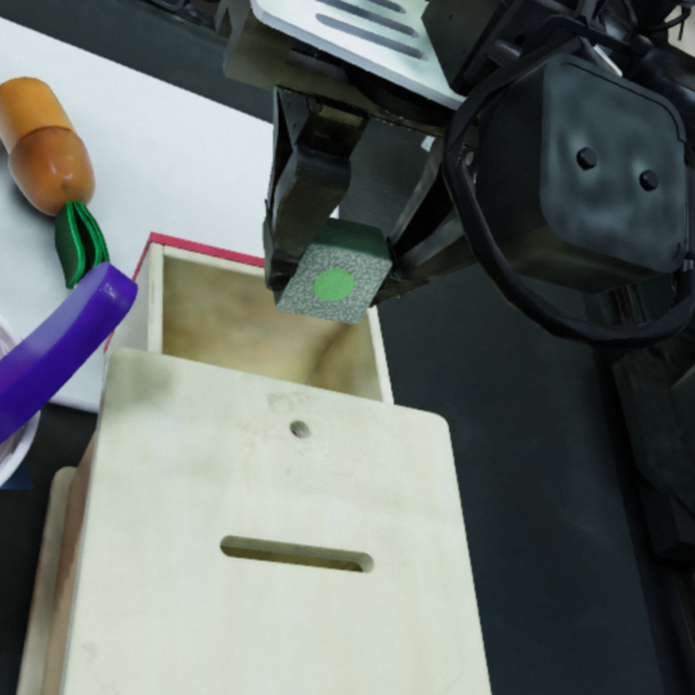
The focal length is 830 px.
Query: Give the 3D distance separating the purple utensil seen at (31, 374) and the orange toy carrot seen at (58, 178).
1. 36 centimetres 2. 21 centimetres
Result: 2. 21 centimetres
Query: Could you check which is nearer to the camera, the purple utensil seen at (31, 374) or the spot at pixel (664, 385)?
1. the spot at pixel (664, 385) 2. the purple utensil seen at (31, 374)
Result: 2. the purple utensil seen at (31, 374)
Query: Between the orange toy carrot seen at (58, 178) and the spot at pixel (464, 217), which is nearer the lens?
1. the orange toy carrot seen at (58, 178) 2. the spot at pixel (464, 217)
Result: 2. the spot at pixel (464, 217)
Query: From where this photo was taken, how far away is the spot at pixel (249, 66)?
1. 24 centimetres 2. 11 centimetres 3. 17 centimetres
Result: 1. 24 centimetres
